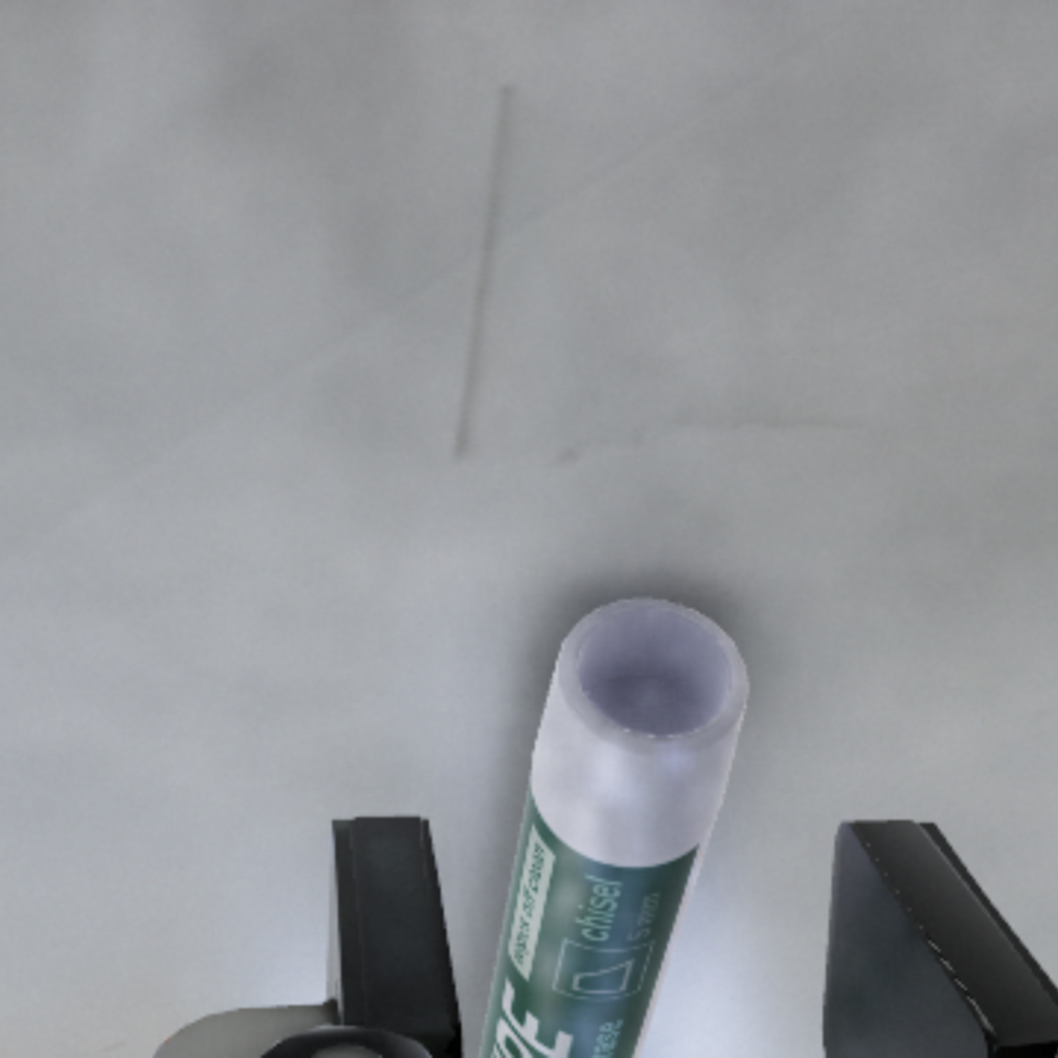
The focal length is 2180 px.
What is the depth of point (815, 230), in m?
0.147
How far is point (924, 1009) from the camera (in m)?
0.146
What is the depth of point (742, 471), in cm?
16.7
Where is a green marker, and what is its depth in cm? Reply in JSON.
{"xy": [612, 868], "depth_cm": 18.1}
